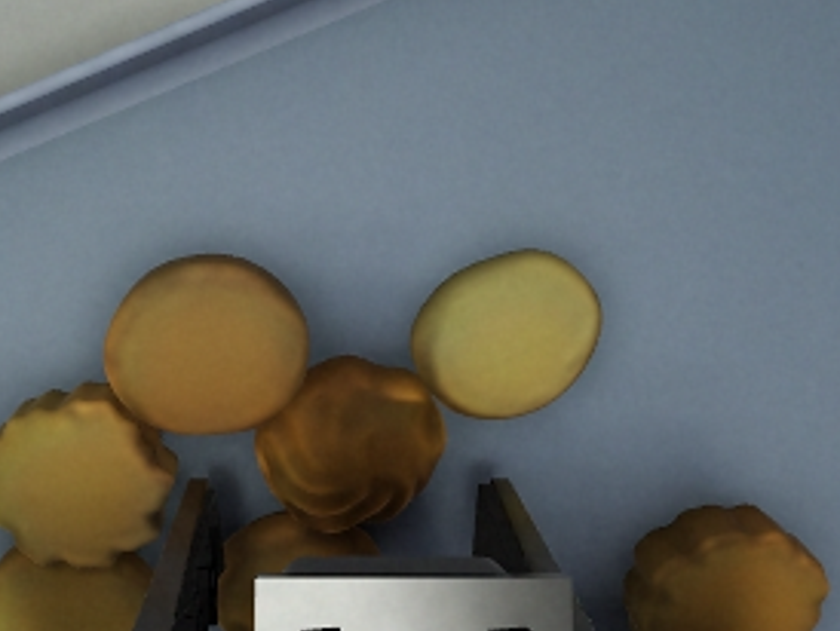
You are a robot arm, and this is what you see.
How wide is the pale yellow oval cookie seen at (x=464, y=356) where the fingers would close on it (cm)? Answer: 4.1
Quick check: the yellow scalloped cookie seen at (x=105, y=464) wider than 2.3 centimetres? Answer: yes
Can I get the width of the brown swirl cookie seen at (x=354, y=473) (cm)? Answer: 4.3
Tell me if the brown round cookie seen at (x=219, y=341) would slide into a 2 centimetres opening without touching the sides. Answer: no
